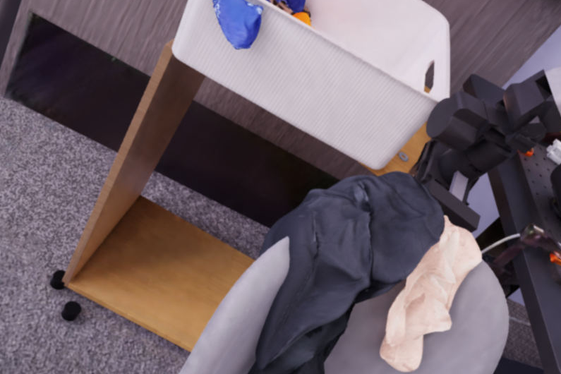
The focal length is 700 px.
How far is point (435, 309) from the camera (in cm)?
81.0
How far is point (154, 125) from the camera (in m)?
1.256
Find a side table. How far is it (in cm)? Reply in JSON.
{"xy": [123, 251], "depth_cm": 152.0}
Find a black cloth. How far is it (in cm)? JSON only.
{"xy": [365, 247], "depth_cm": 70.8}
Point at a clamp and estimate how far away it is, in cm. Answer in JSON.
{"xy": [500, 269], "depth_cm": 99.1}
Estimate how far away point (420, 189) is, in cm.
78.3
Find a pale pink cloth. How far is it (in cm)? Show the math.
Location: (461, 250)
Edges: (392, 366), (469, 232)
Size in the image = sqrt((469 - 392)^2 + (366 - 232)^2) = 155 px
True size ≈ 18.8 cm
Depth = focal length * true size / size in the image = 700 * 18.8 / 155 = 84.9 cm
